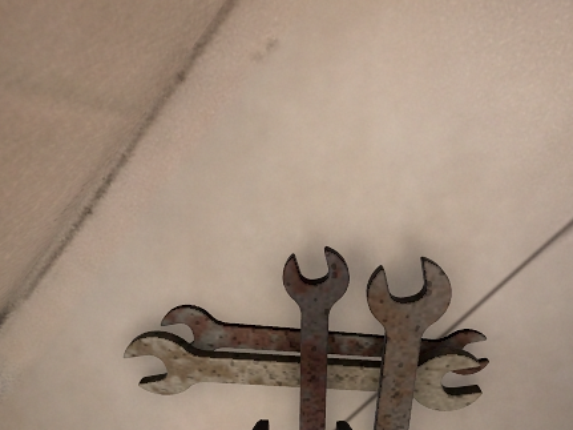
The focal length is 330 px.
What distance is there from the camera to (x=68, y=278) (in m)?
0.130

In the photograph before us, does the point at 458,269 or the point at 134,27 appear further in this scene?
the point at 458,269

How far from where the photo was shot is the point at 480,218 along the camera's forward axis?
109 mm

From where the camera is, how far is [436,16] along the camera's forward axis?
9.9cm

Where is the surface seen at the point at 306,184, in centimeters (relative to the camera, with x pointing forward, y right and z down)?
(11.4, 0.7, -1.1)

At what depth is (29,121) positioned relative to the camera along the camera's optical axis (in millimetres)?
85

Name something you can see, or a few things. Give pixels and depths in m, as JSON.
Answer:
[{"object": "slim rusty wrench", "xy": [285, 337], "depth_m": 0.124}, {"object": "rusty brown wrench", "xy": [311, 401], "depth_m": 0.119}]

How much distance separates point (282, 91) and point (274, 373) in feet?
0.334

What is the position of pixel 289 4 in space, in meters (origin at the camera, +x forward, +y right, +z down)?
(0.103, 0.001, -0.066)

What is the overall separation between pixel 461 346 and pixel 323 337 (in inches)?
2.13

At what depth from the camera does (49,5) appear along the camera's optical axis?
0.071 meters

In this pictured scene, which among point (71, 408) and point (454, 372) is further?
point (71, 408)

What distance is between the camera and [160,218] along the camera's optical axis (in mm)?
122

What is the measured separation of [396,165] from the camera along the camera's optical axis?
0.357 feet

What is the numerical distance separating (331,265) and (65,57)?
0.087 metres

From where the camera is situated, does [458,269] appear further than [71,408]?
No

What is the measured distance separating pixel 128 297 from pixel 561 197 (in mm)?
161

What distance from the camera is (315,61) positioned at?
10.5 cm
